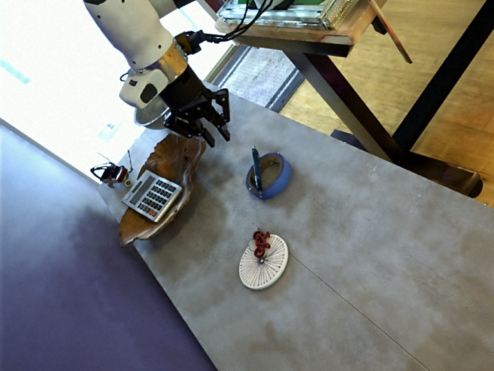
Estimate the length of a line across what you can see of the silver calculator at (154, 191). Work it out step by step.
Real size: about 10.2 cm
Endpoints: (138, 212), (165, 178)
Apparent size = sqrt((165 - 138)^2 + (212 - 178)^2) = 43 px
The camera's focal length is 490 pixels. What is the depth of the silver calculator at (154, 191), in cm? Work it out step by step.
Depth = focal length * real size / apparent size = 490 * 10.2 / 43 = 116.2 cm
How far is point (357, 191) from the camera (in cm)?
82.8
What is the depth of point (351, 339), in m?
0.692
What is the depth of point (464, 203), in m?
0.693
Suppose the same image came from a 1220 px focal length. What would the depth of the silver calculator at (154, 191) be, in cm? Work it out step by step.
Depth = focal length * real size / apparent size = 1220 * 10.2 / 43 = 289.4 cm
